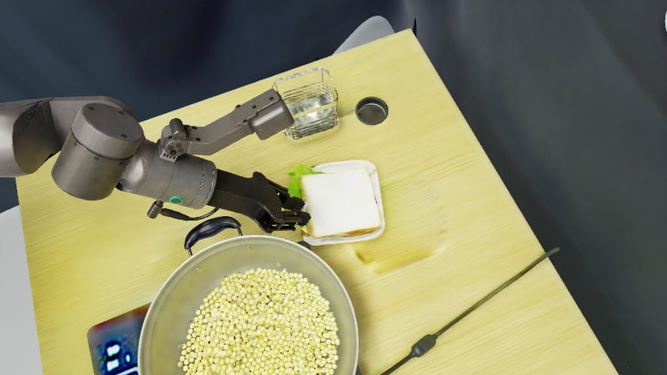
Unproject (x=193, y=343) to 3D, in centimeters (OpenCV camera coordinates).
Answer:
(-20.0, 22.2, 63.8)

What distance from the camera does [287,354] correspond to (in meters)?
0.624

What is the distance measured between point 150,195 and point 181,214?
66mm

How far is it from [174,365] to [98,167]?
0.333 metres

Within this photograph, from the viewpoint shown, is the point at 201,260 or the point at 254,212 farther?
the point at 201,260

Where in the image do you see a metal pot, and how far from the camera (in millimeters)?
(195,273), 627 millimeters

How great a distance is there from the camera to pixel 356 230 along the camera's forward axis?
0.723 metres

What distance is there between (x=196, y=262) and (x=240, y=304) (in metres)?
0.090

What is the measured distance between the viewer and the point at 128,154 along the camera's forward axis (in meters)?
0.421

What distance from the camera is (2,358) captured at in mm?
1412

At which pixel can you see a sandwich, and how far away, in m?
(348, 210), 0.727 m

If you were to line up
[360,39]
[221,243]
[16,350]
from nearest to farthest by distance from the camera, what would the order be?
1. [221,243]
2. [16,350]
3. [360,39]

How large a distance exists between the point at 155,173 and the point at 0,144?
0.126 m

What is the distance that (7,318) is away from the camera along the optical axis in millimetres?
1458

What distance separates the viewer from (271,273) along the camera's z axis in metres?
0.661

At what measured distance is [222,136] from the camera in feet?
1.487

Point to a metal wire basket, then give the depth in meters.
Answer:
(308, 115), 0.831 meters

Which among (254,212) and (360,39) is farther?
(360,39)

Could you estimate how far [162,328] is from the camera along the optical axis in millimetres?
604

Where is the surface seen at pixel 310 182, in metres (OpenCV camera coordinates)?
(-0.038, -0.008, 0.738)
